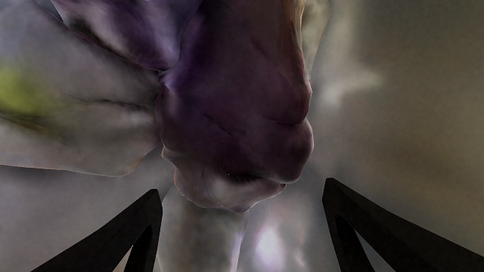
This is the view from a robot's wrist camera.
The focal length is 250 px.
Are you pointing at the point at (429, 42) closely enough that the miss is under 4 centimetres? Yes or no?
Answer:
no
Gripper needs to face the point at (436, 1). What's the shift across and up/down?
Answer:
right by 6.9 centimetres; up by 7.6 centimetres
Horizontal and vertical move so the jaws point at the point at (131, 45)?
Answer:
left by 3.7 centimetres; up by 6.3 centimetres
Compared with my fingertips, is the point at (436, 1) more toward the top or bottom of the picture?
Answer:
top
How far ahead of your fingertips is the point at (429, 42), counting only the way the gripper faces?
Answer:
1.4 centimetres
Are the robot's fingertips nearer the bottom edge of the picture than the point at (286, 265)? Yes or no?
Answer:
no
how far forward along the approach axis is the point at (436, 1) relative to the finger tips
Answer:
1.4 centimetres
